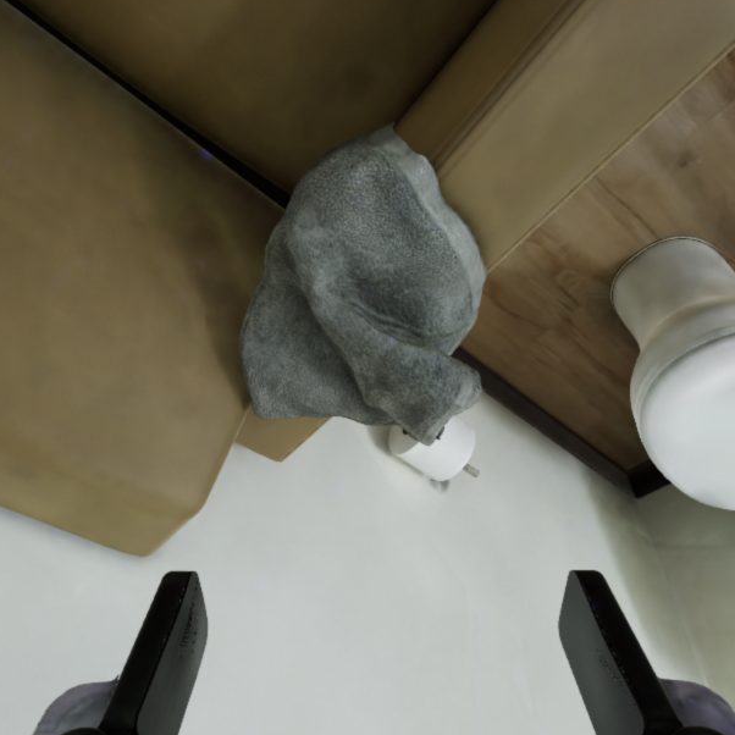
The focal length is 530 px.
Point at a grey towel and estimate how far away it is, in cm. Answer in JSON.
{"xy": [369, 347], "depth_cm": 43.4}
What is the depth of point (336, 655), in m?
0.656
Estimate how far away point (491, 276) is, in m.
1.264
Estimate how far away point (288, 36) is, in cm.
58.2
